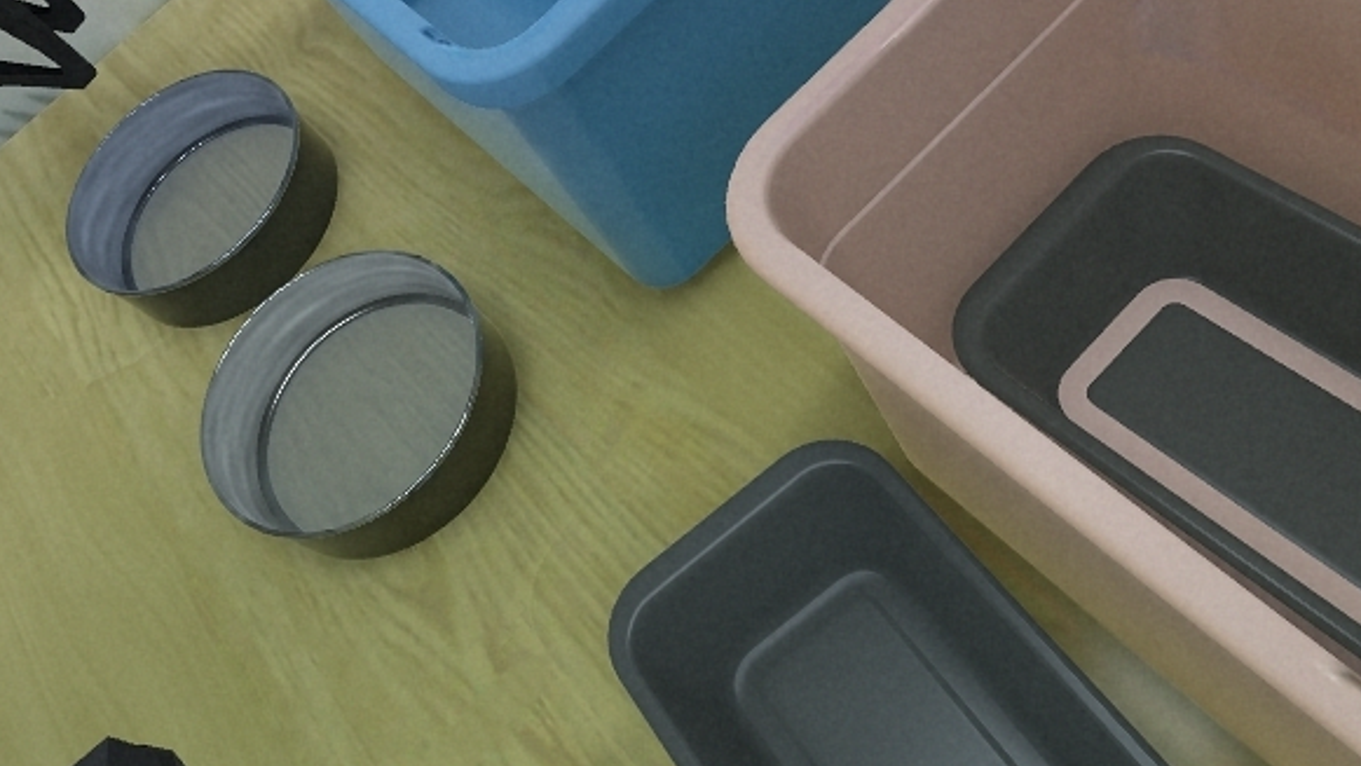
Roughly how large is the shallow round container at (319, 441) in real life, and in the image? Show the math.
True span ≈ 15.2 cm
Edges: (245, 524), (470, 298)
Apparent span = √((470 − 245)² + (524 − 298)²) = 319 px
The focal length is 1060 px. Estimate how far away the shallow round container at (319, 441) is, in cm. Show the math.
Depth = focal length × true span ÷ apparent span = 1060 × 15.2 ÷ 319 = 50.5 cm
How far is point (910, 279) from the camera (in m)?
0.386
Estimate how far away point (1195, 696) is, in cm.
36.3
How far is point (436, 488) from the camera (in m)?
0.468
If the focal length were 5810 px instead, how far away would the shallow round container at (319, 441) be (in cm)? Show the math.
Depth = focal length × true span ÷ apparent span = 5810 × 15.2 ÷ 319 = 276.8 cm
